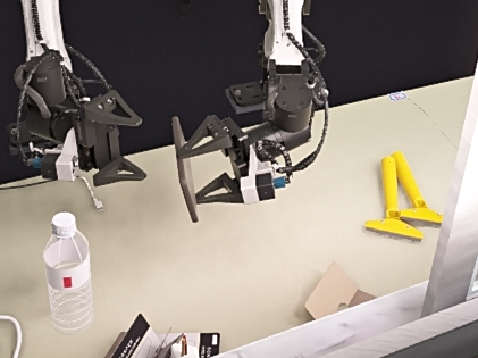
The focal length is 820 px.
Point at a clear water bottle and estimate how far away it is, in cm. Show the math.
Location: (65, 282)
Endpoints: (47, 285), (91, 280)
Size in the image = sqrt((91 - 47)^2 + (285 - 280)^2) = 44 px
Real size: about 6.3 cm
Distance = focal length * real size / size in the image = 820 * 6.3 / 44 = 117.4 cm
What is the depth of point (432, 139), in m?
1.759
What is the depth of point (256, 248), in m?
1.462
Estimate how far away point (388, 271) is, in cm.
144.8
